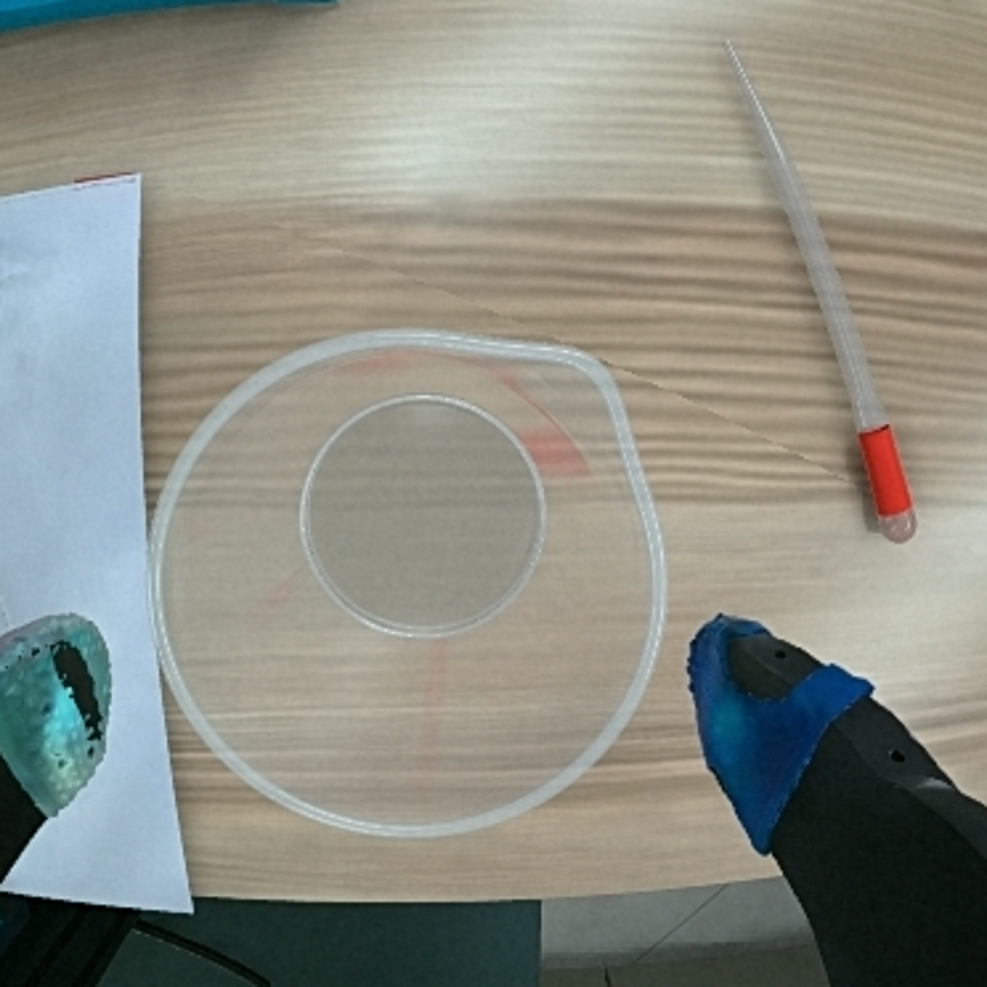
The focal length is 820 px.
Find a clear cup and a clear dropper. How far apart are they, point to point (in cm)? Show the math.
Clear cup: at (343, 494), depth ≈ 20.1 cm
Clear dropper: at (887, 489), depth ≈ 19.9 cm
Gap in the image plane ≈ 14.3 cm
Depth gap = 20.1 - 19.9 = 0.2 cm
Straight-line distance = √(gap in the image plane² + depth gap²) = √(14.3² + 0.2²) = 14.3 cm
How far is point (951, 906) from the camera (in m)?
0.068
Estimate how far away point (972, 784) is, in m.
0.224
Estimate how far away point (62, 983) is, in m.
0.308
